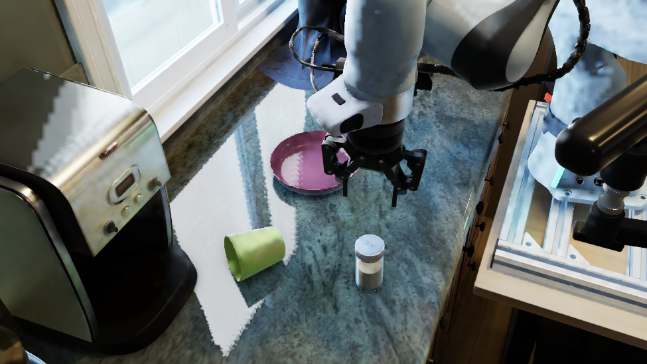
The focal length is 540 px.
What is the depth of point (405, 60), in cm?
59.0
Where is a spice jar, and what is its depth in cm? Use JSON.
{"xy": [367, 271], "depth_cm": 83.6}
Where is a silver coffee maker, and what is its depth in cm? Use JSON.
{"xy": [84, 244], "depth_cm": 65.0}
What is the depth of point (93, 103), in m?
0.69
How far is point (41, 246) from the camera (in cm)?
64.6
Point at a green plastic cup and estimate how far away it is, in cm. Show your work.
Location: (251, 247)
Edges: (248, 230), (262, 270)
Span in pixels = √((262 - 248)² + (270 - 230)²) = 42 px
Physical span ≈ 6.8 cm
Distance = focal length · physical span / span in pixels = 540 · 6.8 / 42 = 87.4 cm
